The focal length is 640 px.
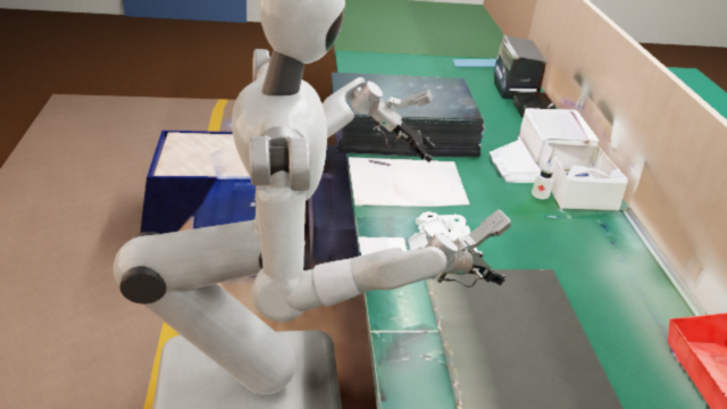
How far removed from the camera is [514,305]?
5.638 feet

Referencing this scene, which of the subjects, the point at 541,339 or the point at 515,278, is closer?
the point at 541,339

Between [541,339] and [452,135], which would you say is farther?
[452,135]

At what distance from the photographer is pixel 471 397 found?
1.46 m

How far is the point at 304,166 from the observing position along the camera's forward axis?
124.7 cm

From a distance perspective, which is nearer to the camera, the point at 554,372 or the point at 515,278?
the point at 554,372

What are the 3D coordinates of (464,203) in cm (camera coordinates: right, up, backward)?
(32.7, 0.2, -209.6)

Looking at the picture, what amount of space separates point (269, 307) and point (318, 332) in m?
0.87

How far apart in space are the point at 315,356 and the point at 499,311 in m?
0.70

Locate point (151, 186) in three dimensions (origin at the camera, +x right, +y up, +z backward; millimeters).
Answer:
(-870, 72, -2647)

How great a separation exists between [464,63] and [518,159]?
91.6cm

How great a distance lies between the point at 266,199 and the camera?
4.188ft

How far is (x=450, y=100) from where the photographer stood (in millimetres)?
2368

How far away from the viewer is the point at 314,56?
4.490ft

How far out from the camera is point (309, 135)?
138.0 cm

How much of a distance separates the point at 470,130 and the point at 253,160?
121.9cm

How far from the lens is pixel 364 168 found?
2222mm
